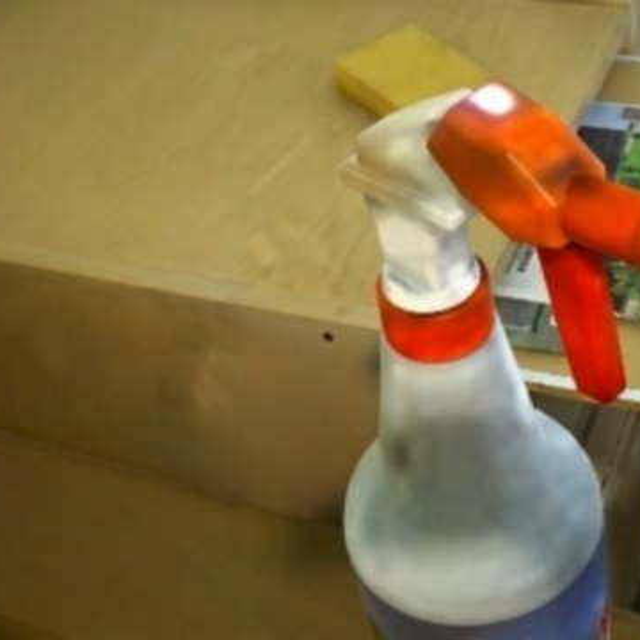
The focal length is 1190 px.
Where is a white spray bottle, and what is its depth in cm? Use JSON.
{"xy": [432, 493], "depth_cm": 35.0}
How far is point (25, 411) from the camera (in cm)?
81.8
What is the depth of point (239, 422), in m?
0.73
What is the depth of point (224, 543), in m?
0.58
